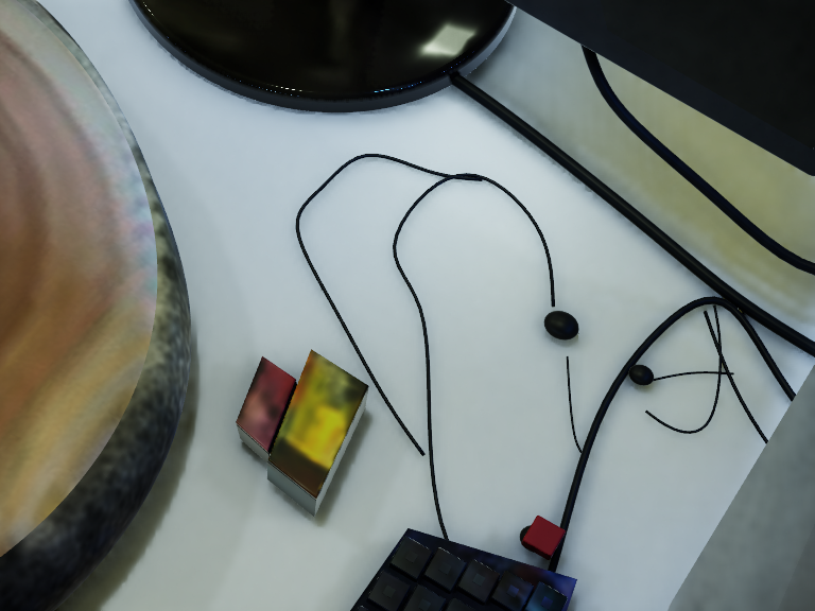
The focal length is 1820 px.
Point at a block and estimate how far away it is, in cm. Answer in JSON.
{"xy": [319, 408], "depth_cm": 78.3}
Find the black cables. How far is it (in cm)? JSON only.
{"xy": [691, 262], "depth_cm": 85.9}
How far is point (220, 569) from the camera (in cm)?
77.3
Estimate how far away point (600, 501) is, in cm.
80.3
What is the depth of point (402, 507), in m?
0.794
